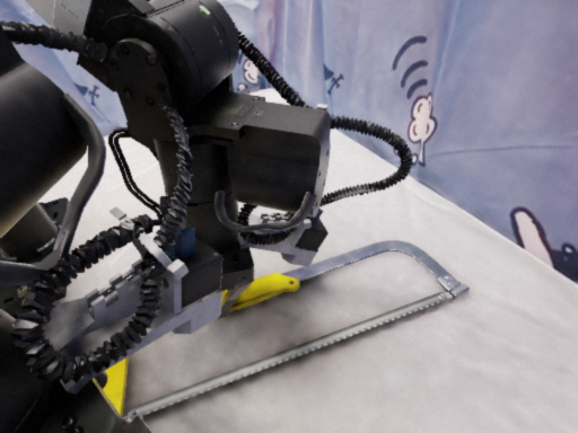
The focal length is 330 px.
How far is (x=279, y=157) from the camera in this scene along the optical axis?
0.21 meters

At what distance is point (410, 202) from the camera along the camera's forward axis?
1.512ft

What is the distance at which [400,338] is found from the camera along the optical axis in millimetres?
315

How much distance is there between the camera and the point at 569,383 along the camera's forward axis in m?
0.27

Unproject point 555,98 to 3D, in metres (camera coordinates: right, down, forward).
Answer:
(0.262, -0.116, 0.324)

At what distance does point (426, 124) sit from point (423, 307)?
0.25 metres

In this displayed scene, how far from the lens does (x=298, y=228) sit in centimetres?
31.2

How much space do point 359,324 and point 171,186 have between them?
0.21m

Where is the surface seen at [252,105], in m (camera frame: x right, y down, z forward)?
(-0.025, -0.075, 0.223)

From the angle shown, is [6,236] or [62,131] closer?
[62,131]

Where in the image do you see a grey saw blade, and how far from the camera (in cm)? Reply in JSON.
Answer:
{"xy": [198, 387], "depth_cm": 28.9}

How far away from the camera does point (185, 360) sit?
1.054ft

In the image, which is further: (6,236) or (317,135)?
(6,236)

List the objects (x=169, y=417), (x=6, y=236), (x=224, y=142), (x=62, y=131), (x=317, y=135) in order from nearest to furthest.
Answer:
(x=62, y=131)
(x=317, y=135)
(x=224, y=142)
(x=169, y=417)
(x=6, y=236)

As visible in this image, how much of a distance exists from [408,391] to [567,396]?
123 mm

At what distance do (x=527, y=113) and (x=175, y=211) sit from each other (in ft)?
1.23

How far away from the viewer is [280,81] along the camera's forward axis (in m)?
0.23

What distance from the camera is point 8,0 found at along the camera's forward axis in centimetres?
56.5
